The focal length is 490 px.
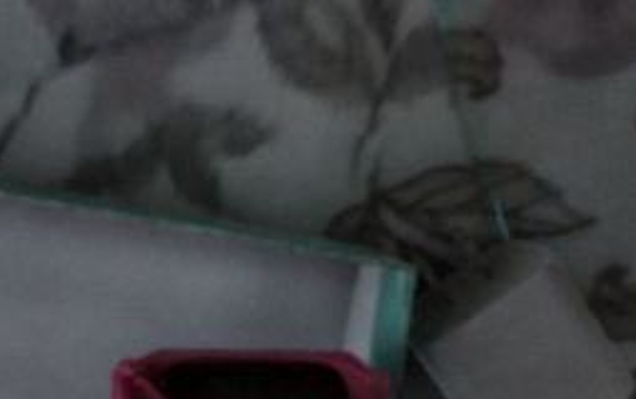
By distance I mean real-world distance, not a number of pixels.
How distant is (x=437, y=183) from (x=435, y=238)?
0.016 meters

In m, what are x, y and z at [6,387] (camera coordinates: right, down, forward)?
(-0.094, 0.057, 0.133)

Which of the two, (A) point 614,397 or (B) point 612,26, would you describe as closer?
(A) point 614,397

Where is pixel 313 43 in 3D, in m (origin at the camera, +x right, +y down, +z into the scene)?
(-0.003, -0.042, 0.139)

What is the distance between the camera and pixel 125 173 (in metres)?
0.135

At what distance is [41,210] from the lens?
130 millimetres

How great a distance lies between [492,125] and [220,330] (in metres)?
0.099

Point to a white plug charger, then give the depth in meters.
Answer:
(510, 300), 0.121 meters

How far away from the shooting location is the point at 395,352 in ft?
0.388

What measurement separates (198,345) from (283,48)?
0.089 meters

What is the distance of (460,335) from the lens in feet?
0.396

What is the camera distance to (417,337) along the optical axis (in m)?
0.127

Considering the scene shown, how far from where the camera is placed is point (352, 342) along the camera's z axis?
0.140m

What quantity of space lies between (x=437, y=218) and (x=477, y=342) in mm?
40

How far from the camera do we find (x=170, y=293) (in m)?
0.137

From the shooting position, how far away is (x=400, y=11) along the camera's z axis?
0.464ft
